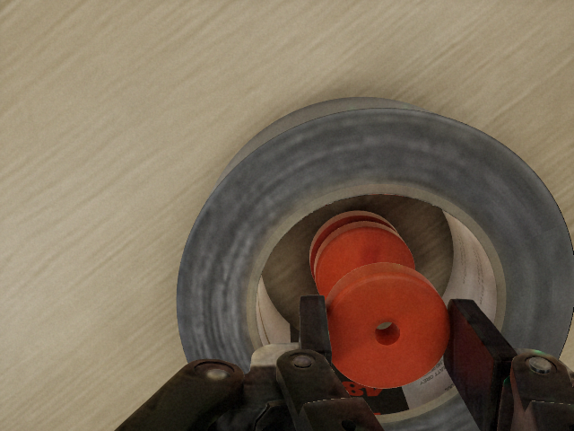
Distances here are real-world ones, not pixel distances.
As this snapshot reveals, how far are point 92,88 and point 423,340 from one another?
0.146 metres

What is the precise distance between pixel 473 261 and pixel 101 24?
157mm

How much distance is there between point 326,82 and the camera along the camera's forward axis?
21.0 centimetres

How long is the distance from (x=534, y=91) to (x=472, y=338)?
0.110 m

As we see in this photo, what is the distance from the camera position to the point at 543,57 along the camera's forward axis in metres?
0.209

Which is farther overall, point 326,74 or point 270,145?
point 326,74

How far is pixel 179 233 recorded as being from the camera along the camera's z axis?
0.737ft

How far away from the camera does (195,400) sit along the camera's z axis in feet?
0.352

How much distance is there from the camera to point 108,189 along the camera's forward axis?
22.0 cm

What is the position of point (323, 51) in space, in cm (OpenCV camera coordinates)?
(1.3, -5.9, 20.8)

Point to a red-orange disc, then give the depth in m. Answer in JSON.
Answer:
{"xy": [404, 301], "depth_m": 0.162}

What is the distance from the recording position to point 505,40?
0.207 metres

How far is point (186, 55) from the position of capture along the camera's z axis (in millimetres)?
208

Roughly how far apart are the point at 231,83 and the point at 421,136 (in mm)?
78

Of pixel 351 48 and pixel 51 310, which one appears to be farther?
pixel 51 310

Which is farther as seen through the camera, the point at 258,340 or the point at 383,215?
the point at 383,215

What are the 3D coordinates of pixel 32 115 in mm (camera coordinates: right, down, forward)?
(-95, -37, 213)

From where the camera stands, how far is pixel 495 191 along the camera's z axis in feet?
0.564
